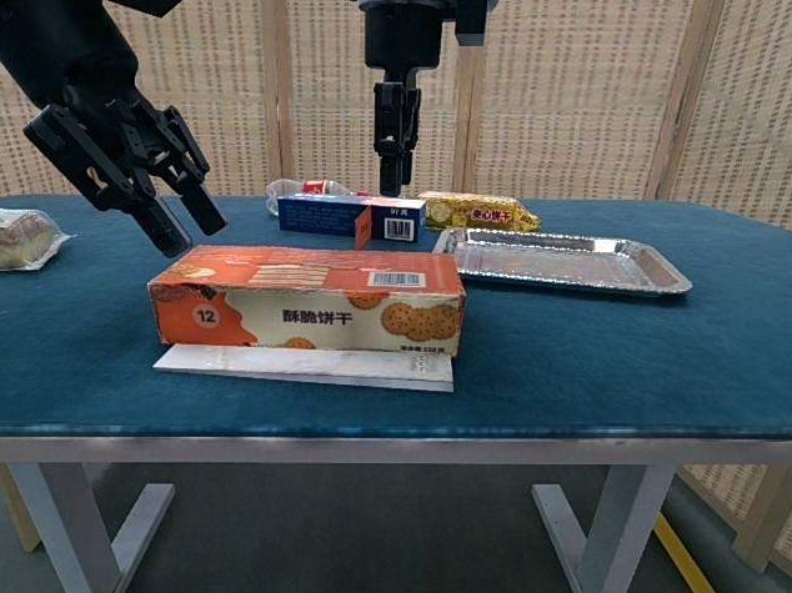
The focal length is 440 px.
Operator: Find the depth of the tray. Use m.
Robot: 0.515
Operator: what is distance between the orange snack box at pixel [340, 285] and the white book at pixel [286, 366]
Use m.
Robot: 0.068
